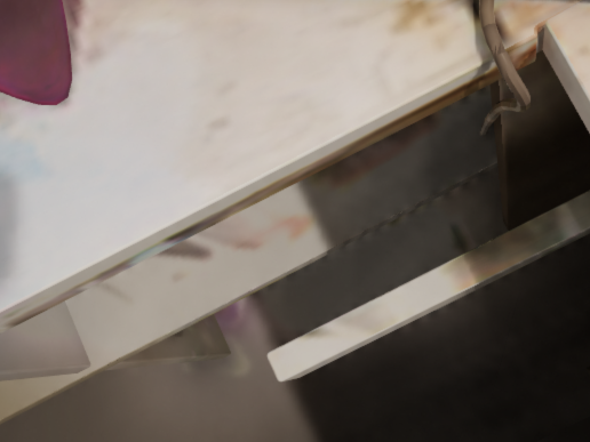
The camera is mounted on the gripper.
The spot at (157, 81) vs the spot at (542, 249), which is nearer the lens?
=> The spot at (157, 81)
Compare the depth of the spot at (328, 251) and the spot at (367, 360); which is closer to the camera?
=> The spot at (328, 251)
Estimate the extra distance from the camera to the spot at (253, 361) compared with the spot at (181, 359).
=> ~0.149 m
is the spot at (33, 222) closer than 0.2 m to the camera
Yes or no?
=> No
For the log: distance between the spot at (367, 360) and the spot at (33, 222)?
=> ~0.747 m
